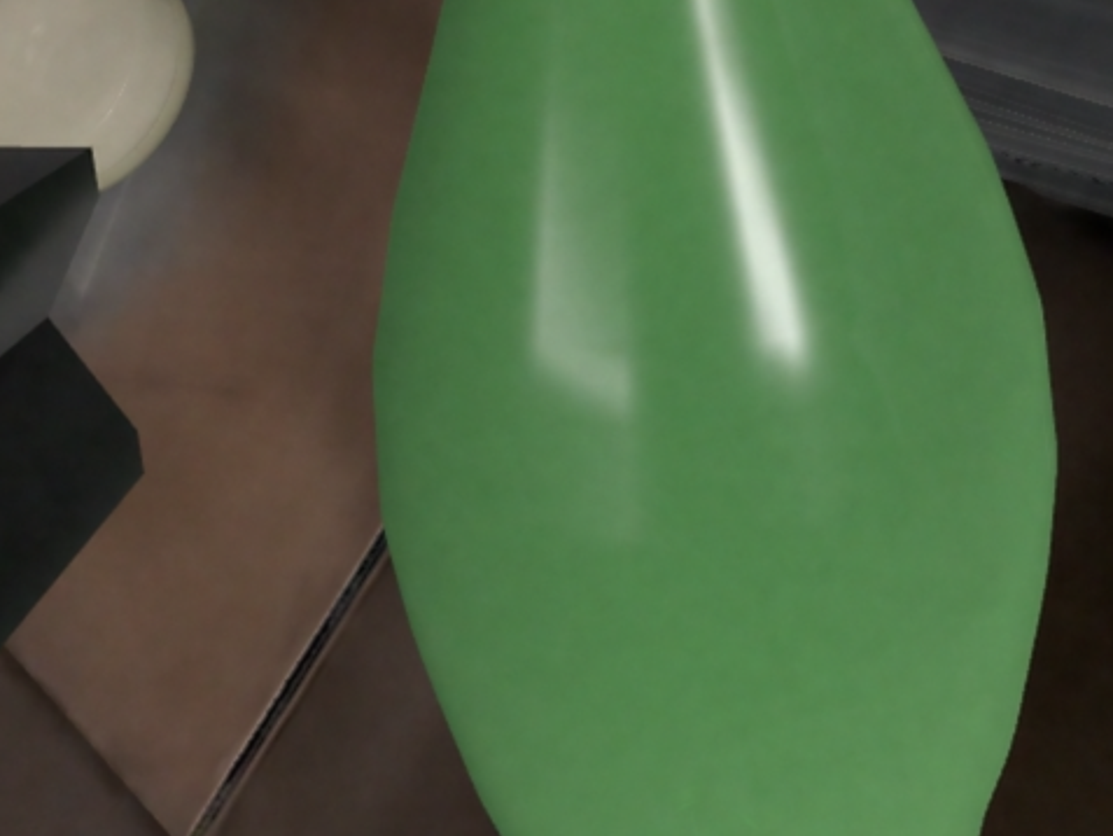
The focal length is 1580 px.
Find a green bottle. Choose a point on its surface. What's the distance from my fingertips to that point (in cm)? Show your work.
Where the fingertips would meet: at (740, 252), depth ≈ 11.0 cm
Green bottle: at (640, 440), depth ≈ 13.1 cm
Ahead = object depth - fingertip depth = 13.1 - 11.0 = 2.1 cm
Right of the fingertips ≈ -0.8 cm
Down from the fingertips ≈ 1.4 cm
Total distance = √(ahead² + right² + down²) = √(2.1² + (-0.8)² + 1.4²) = 2.6 cm
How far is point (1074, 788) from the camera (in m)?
0.290
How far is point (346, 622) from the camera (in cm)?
37.6
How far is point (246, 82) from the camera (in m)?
0.439
